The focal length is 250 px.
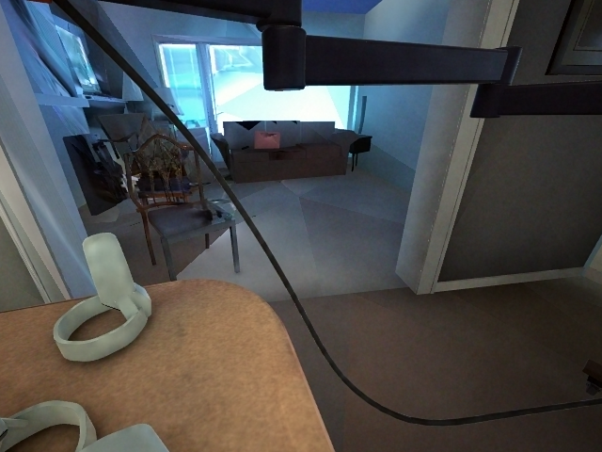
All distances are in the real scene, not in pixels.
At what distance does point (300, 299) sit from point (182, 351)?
128.8 centimetres

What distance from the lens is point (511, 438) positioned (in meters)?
0.92

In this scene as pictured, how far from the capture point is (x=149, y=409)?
0.23 meters

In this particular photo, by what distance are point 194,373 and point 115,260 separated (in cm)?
15.3

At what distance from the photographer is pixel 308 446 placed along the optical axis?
0.21 m

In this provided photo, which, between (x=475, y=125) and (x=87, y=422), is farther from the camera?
(x=475, y=125)

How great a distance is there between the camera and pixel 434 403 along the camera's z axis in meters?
1.01

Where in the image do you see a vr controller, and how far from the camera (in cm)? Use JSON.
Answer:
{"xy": [102, 266], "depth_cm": 26.6}

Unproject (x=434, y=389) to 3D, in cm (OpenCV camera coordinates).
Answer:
(54.2, 67.4, 106.3)

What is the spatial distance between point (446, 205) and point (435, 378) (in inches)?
32.44

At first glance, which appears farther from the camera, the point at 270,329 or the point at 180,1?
the point at 270,329

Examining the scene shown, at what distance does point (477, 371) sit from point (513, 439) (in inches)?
10.05

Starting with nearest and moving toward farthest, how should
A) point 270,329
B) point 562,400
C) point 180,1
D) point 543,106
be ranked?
point 180,1
point 543,106
point 270,329
point 562,400

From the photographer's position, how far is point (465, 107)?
1171 millimetres

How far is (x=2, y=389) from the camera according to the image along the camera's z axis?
0.23 metres

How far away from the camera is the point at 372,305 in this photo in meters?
1.50

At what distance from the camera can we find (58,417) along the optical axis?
0.20 meters

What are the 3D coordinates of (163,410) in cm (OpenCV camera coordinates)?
(-12.9, 17.2, 22.6)

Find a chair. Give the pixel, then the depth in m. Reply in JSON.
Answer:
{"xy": [203, 215], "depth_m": 1.546}
